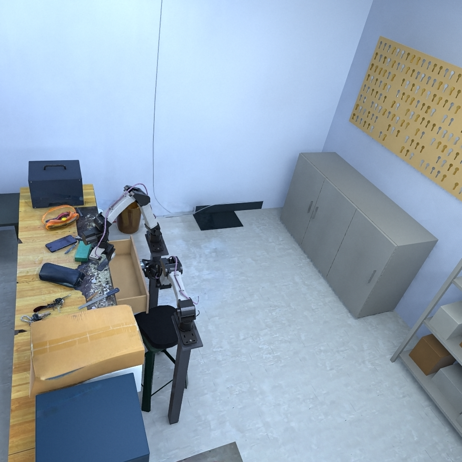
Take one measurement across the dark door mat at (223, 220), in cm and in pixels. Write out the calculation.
Actual span ~ 49.9 cm
Endpoints: (196, 222), (239, 219)
Span in pixels = sqrt((239 - 196)**2 + (222 - 219)**2) = 43 px
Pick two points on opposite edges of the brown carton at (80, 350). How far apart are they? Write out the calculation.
Actual span ~ 27.2 cm
Endpoints: (70, 313), (89, 379)
Span in pixels = sqrt((89 - 70)**2 + (379 - 313)**2) = 69 px
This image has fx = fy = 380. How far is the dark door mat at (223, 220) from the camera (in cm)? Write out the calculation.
Depth = focal length * actual span / span in pixels = 380 * 49.9 / 43 = 441.0 cm
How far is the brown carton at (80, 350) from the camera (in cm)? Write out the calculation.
Depth = focal length * actual span / span in pixels = 380 * 27.2 / 69 = 149.8 cm
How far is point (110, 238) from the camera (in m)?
3.727
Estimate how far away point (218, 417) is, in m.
2.515
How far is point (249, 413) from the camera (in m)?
2.573
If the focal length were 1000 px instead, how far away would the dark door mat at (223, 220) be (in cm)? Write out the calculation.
Depth = focal length * actual span / span in pixels = 1000 * 49.9 / 43 = 1160.5 cm
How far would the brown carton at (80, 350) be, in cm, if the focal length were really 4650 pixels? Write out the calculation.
Depth = focal length * actual span / span in pixels = 4650 * 27.2 / 69 = 1833.0 cm
